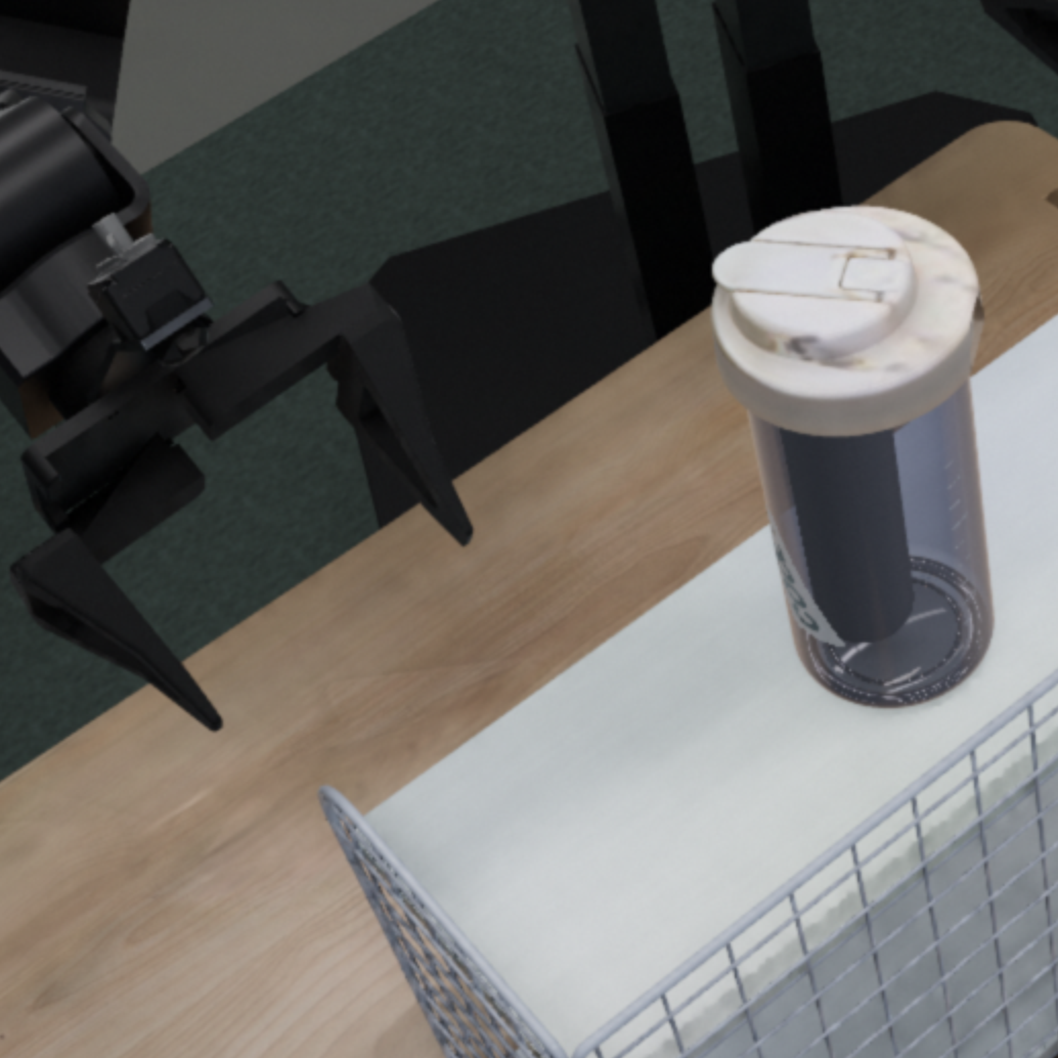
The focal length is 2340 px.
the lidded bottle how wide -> about 70 millimetres
